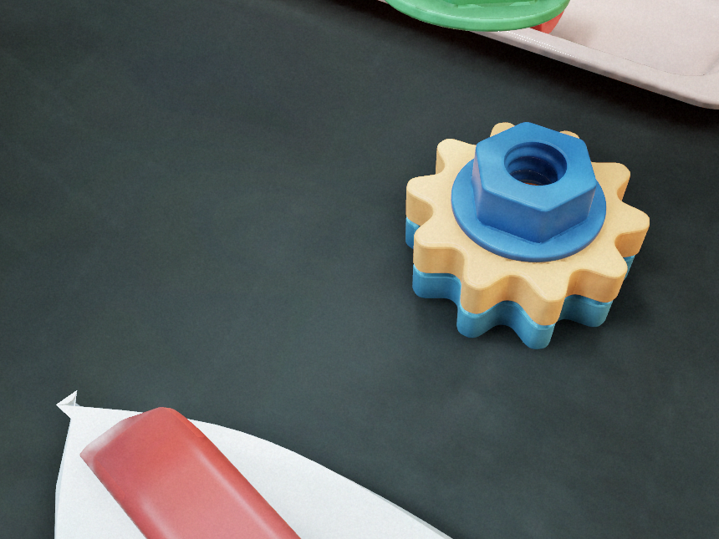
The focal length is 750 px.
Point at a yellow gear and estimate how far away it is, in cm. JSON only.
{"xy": [554, 282], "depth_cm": 15.3}
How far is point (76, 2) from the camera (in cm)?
24.6
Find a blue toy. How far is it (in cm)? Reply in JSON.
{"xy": [566, 165], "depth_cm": 15.7}
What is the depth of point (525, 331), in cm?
16.5
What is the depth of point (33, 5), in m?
0.244
